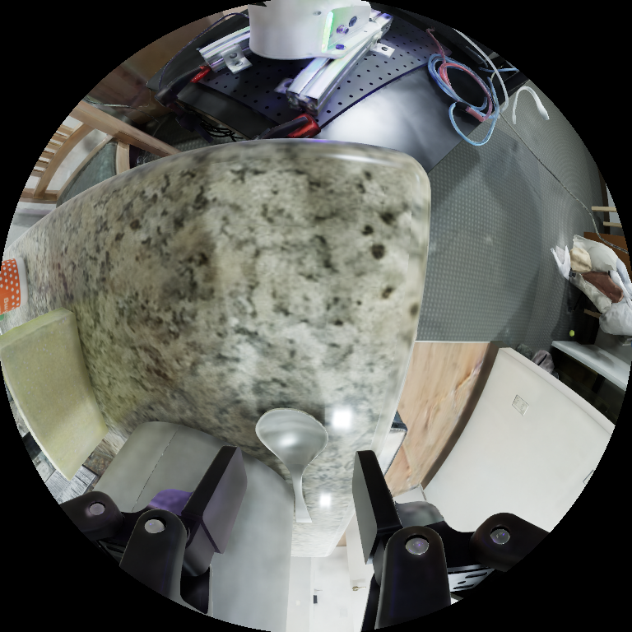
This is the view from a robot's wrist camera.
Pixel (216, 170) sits 6.7 cm from the camera.
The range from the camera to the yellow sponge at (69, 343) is 7.8 cm.
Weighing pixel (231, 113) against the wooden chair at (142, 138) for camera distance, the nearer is pixel (231, 113).
